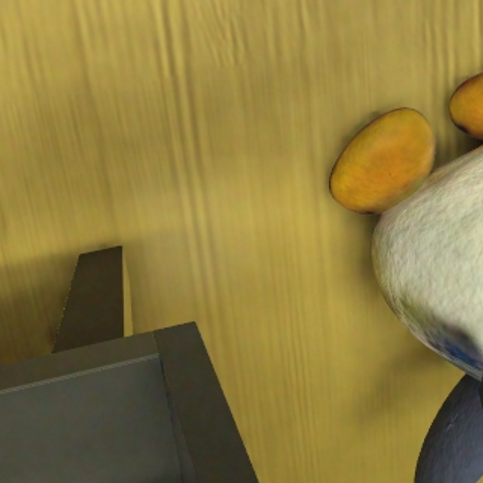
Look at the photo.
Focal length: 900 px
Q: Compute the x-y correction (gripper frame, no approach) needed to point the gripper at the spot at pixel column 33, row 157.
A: left 7.5 cm, down 5.2 cm
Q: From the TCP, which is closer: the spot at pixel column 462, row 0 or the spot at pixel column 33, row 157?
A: spot at pixel column 33, row 157
